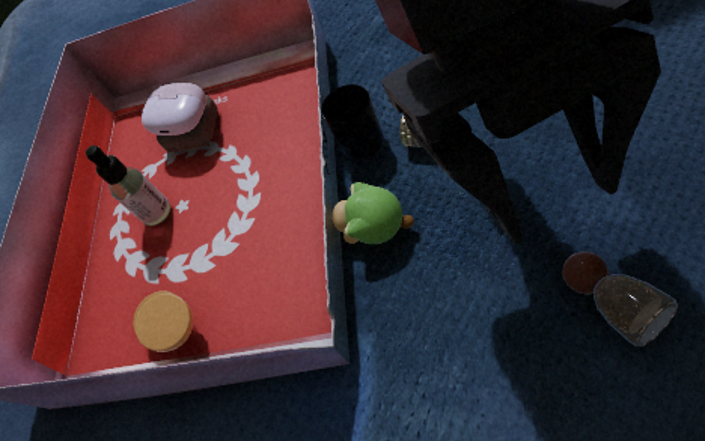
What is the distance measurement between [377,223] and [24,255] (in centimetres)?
26.5

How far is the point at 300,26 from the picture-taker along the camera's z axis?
513mm

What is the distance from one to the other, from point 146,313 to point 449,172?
235 millimetres

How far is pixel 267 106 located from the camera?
49.8cm

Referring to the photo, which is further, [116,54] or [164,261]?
[116,54]

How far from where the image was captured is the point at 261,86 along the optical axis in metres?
0.513

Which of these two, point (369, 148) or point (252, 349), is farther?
point (369, 148)

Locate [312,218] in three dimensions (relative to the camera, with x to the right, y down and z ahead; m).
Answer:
(-0.029, -0.001, 0.423)

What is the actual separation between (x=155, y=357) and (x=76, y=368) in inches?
2.66

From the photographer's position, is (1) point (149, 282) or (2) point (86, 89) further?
(2) point (86, 89)

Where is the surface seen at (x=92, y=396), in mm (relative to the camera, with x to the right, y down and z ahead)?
(-174, 118, 381)

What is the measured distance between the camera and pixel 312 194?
0.435 meters

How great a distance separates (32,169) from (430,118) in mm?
354

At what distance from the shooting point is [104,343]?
1.381 feet

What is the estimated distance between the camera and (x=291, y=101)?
0.492 meters

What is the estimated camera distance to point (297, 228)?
42.3 centimetres

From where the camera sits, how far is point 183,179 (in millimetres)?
484
